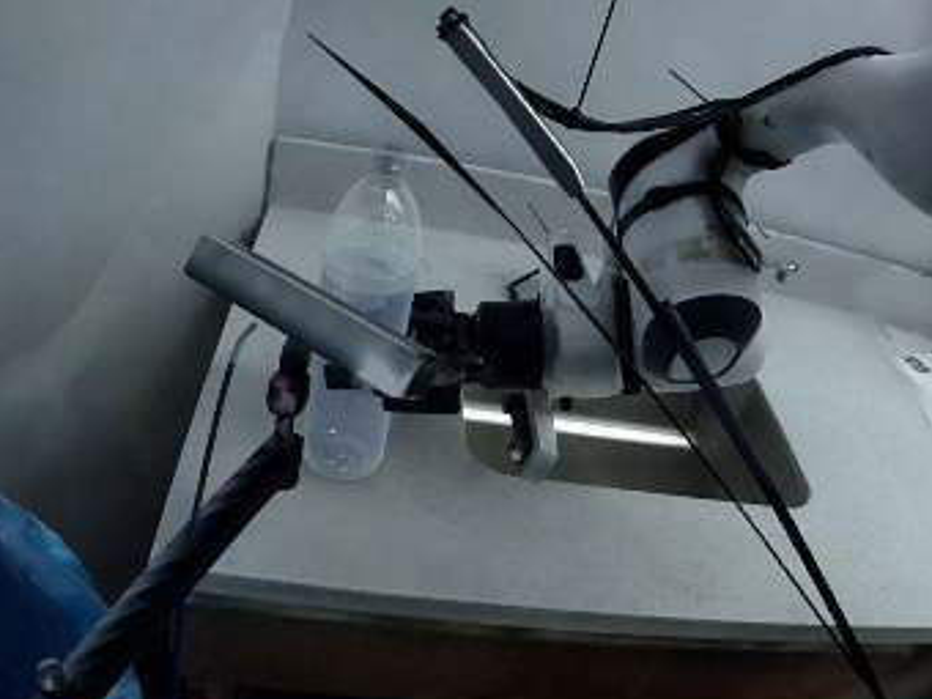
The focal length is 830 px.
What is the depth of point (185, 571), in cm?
44.6
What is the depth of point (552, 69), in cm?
97.1
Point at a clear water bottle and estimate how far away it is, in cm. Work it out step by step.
Location: (365, 267)
Edge pixels: (329, 226), (421, 242)
Size in the image = √((421 − 329)² + (242 − 226)²) = 93 px
Physical size ≈ 6.6 cm
Distance from the camera = focal length × physical size ÷ size in the image = 830 × 6.6 ÷ 93 = 58.9 cm
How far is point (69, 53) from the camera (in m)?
0.730
